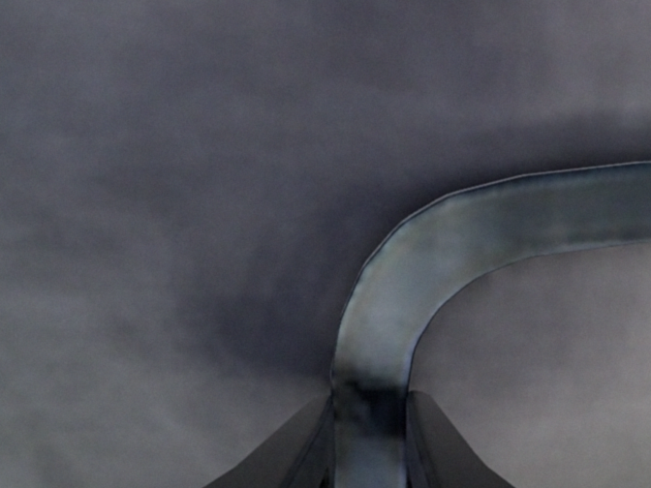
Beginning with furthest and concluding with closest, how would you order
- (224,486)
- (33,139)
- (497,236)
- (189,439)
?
(189,439) → (33,139) → (497,236) → (224,486)

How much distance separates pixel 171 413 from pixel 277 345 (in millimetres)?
35

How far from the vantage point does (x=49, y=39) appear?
0.088 metres

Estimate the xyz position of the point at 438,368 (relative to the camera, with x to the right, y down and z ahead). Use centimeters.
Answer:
(2.9, 3.1, 10.2)

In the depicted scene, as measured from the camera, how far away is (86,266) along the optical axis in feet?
0.340

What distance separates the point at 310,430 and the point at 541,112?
7.6 cm

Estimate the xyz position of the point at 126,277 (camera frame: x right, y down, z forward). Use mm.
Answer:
(-44, 8, 103)

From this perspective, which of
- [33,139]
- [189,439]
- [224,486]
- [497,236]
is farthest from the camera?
[189,439]

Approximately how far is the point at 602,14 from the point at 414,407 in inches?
3.34

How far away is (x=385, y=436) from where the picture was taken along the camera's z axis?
0.288ft

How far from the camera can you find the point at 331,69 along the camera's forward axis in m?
0.083

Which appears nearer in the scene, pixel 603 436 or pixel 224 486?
pixel 224 486

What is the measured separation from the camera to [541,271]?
0.090 m

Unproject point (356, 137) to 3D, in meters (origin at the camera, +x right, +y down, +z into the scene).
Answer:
(0.007, -0.023, 0.086)

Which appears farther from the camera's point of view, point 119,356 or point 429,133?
point 119,356

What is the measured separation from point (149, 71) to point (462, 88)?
0.063 m

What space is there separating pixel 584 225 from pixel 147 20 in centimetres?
9.2

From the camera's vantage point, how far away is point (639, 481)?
0.106m

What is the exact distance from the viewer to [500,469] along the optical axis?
0.109 m

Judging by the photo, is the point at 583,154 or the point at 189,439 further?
the point at 189,439

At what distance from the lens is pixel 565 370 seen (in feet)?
0.320

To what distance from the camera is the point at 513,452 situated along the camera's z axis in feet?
0.352

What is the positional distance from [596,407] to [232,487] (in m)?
0.096
